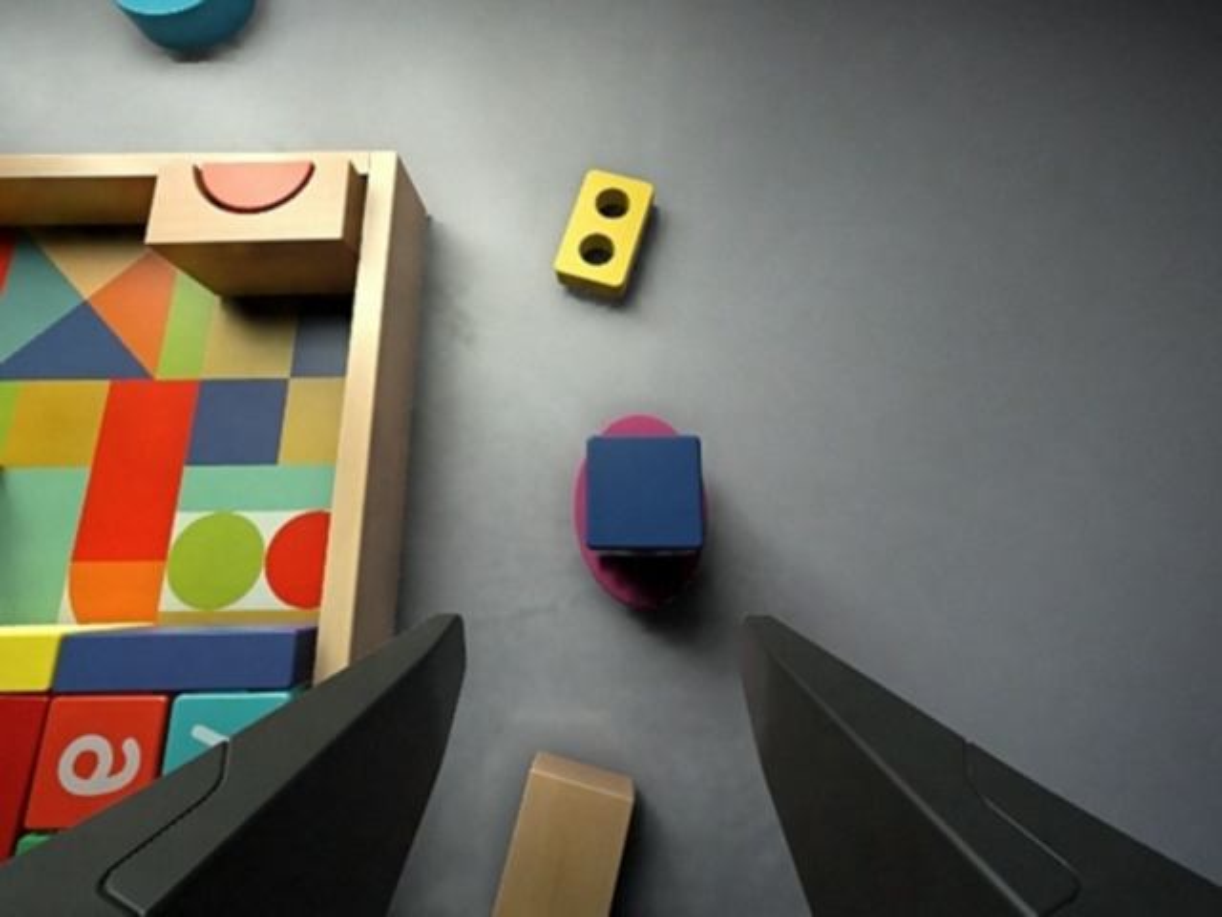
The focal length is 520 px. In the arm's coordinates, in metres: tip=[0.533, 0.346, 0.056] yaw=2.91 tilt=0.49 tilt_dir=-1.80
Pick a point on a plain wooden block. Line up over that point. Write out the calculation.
Plain wooden block: at (583, 809)
Where the gripper would land: (606, 612)
Gap right in the image: about -0.006 m
Gap up in the image: about -0.051 m
Image right, in the arm's axes = (cos(yaw), sin(yaw)) = (cos(2.91), sin(2.91)) = (-0.973, 0.230)
Image up, in the arm's axes = (-sin(yaw), cos(yaw)) = (-0.230, -0.973)
Move = gap right * image right + gap up * image up = -0.006 * (-0.973, 0.230) + (-0.051) * (-0.230, -0.973) = (0.018, 0.048) m
New position = tip + move = (0.533, 0.346) + (0.018, 0.048) = (0.551, 0.394) m
Distance to move = sqrt(0.018^2 + 0.048^2) = 0.051 m
Already lined up (within 0.02 m)? 0.051 >= 0.02, so no
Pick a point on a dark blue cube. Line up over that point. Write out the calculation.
Dark blue cube: at (659, 512)
Where the gripper would land: (606, 612)
Gap right in the image: about 0.013 m
Gap up in the image: about 0.026 m
Image right, in the arm's axes = (cos(yaw), sin(yaw)) = (cos(2.91), sin(2.91)) = (-0.973, 0.230)
Image up, in the arm's axes = (-sin(yaw), cos(yaw)) = (-0.230, -0.973)
Move = gap right * image right + gap up * image up = 0.013 * (-0.973, 0.230) + 0.026 * (-0.230, -0.973) = (-0.019, -0.022) m
New position = tip + move = (0.533, 0.346) + (-0.019, -0.022) = (0.514, 0.324) m
Distance to move = sqrt((-0.019)^2 + (-0.022)^2) = 0.029 m
Already lined up (within 0.02 m)? 0.029 >= 0.02, so no
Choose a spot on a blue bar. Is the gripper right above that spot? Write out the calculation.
Blue bar: at (262, 642)
Where the gripper would land: (606, 612)
Gap right in the image: about -0.085 m
Gap up in the image: about -0.006 m
Image right, in the arm's axes = (cos(yaw), sin(yaw)) = (cos(2.91), sin(2.91)) = (-0.973, 0.230)
Image up, in the arm's axes = (-sin(yaw), cos(yaw)) = (-0.230, -0.973)
Move = gap right * image right + gap up * image up = -0.085 * (-0.973, 0.230) + (-0.006) * (-0.230, -0.973) = (0.084, -0.014) m
New position = tip + move = (0.533, 0.346) + (0.084, -0.014) = (0.617, 0.332) m
Distance to move = sqrt(0.084^2 + (-0.014)^2) = 0.085 m
Lined up (within 0.02 m)? 0.085 >= 0.02, so no
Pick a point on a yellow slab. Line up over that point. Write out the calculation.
Yellow slab: at (621, 193)
Where the gripper would land: (606, 612)
Gap right in the image: about 0.006 m
Gap up in the image: about 0.149 m
Image right, in the arm's axes = (cos(yaw), sin(yaw)) = (cos(2.91), sin(2.91)) = (-0.973, 0.230)
Image up, in the arm's axes = (-sin(yaw), cos(yaw)) = (-0.230, -0.973)
Move = gap right * image right + gap up * image up = 0.006 * (-0.973, 0.230) + 0.149 * (-0.230, -0.973) = (-0.040, -0.144) m
New position = tip + move = (0.533, 0.346) + (-0.040, -0.144) = (0.493, 0.202) m
Distance to move = sqrt((-0.040)^2 + (-0.144)^2) = 0.149 m
Already lined up (within 0.02 m)? 0.149 >= 0.02, so no
